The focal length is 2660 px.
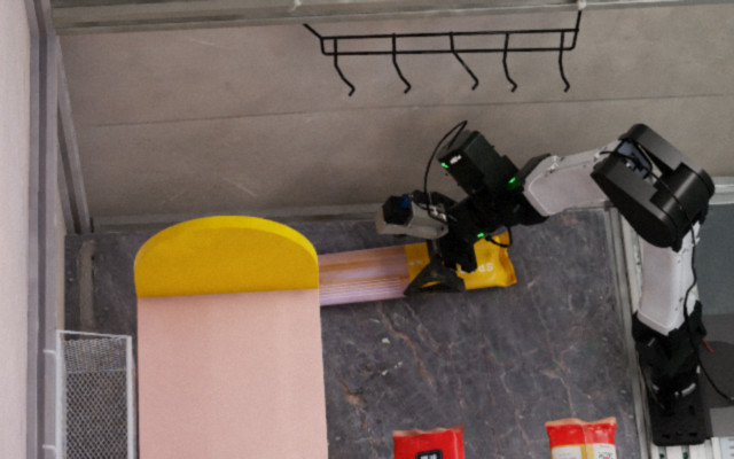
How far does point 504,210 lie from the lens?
3.345m

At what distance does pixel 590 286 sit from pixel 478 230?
0.685 feet

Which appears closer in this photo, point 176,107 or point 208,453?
point 208,453

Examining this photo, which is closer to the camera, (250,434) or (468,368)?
(250,434)

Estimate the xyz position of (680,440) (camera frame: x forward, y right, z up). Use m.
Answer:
(3.412, 0.402, -0.270)

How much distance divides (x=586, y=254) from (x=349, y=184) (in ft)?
1.104

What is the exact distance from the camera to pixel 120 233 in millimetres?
3597

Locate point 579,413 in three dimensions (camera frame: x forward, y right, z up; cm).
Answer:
(345.1, 27.6, -23.8)

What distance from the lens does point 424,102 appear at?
3.473 metres

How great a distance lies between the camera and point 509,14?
10.895 ft

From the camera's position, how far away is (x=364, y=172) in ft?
11.826

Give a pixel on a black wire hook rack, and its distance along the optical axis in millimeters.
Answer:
(335, 54), 3302 millimeters

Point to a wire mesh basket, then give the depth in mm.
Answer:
(132,420), 2992 mm

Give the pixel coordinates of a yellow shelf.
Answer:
(235, 296)

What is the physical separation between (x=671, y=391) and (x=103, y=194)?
31.91 inches

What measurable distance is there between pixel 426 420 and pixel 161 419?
21.64 inches

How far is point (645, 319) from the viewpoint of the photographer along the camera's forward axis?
3336 millimetres

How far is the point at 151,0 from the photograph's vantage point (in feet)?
10.536

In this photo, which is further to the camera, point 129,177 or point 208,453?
point 129,177

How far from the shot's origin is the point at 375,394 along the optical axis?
11.373 feet
